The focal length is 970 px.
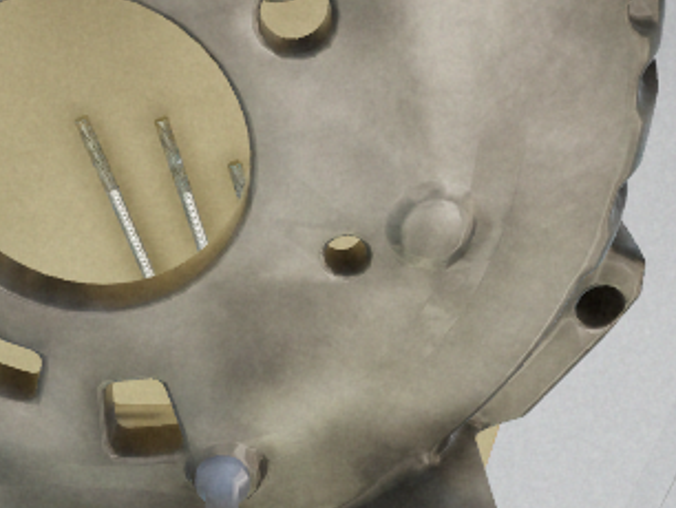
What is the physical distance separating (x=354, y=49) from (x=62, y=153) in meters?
0.219

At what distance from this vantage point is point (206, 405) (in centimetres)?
11.3

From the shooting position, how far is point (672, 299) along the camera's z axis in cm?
122.8

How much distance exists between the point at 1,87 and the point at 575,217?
222mm

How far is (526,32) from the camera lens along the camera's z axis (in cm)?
9.7

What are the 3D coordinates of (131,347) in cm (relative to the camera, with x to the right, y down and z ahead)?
(-2.4, 1.1, 10.8)

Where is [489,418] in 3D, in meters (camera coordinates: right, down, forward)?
(0.021, 0.023, 0.134)

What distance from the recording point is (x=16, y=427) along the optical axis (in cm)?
11.2

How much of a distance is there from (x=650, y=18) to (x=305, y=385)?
52mm

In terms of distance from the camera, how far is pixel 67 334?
107mm

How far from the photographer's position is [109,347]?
10.8 cm

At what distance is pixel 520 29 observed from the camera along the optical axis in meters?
0.096

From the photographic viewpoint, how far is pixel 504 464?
1321 millimetres

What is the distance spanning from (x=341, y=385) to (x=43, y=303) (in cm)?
3.6
